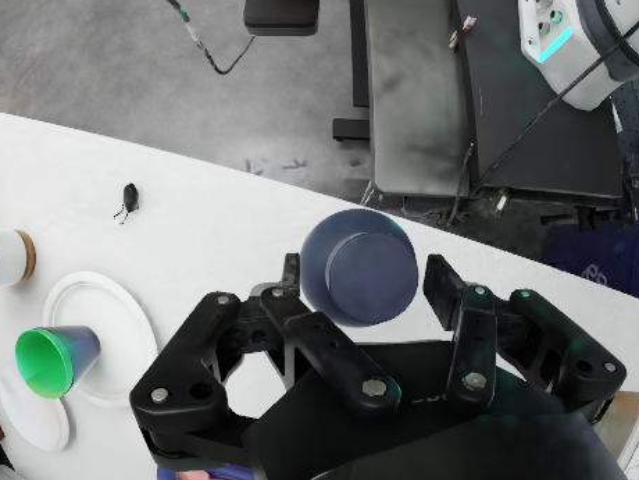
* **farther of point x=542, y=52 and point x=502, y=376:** point x=542, y=52
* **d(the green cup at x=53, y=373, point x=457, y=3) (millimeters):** 682
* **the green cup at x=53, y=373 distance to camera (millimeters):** 309
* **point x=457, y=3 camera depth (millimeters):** 364
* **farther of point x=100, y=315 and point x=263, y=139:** point x=263, y=139
